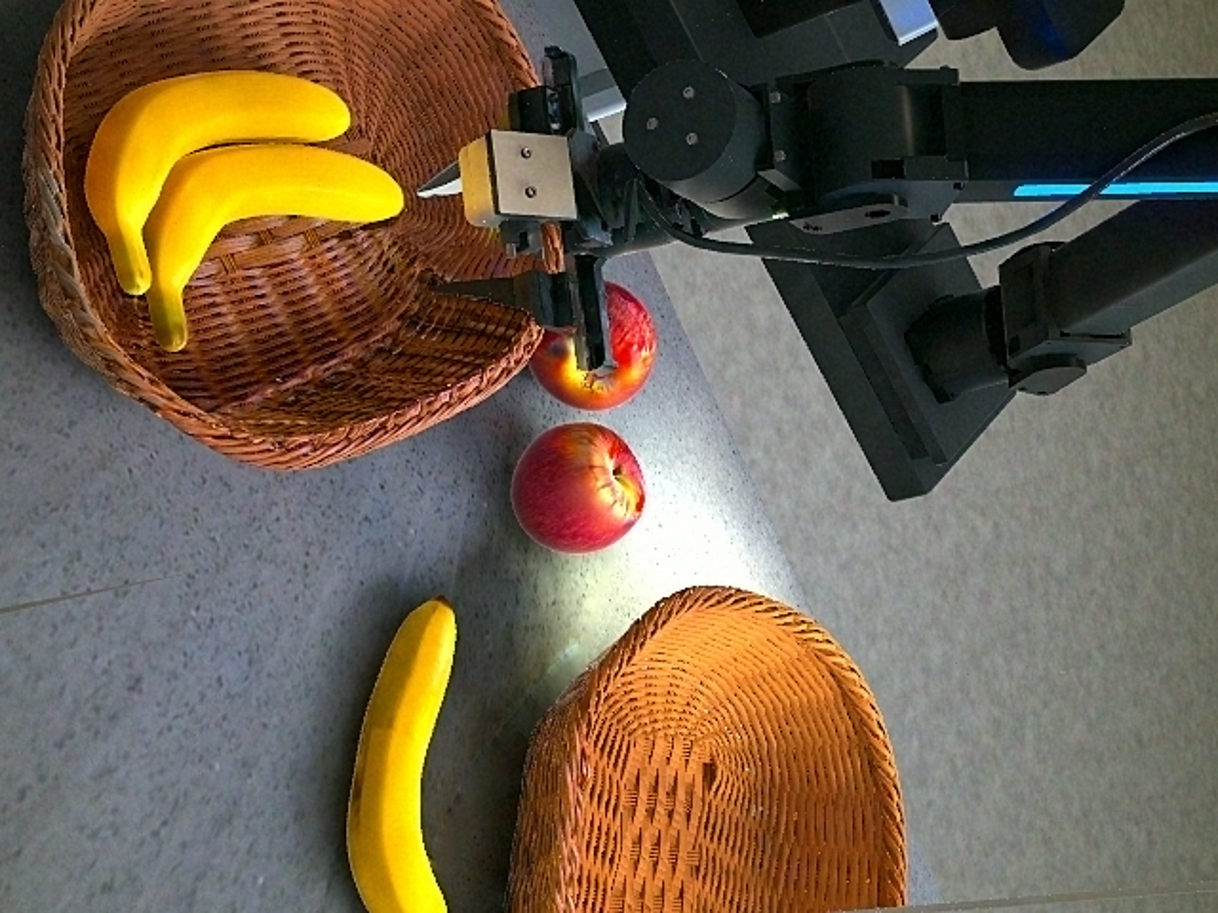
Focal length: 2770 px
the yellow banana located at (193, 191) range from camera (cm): 143
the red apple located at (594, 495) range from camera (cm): 157
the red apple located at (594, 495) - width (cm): 8
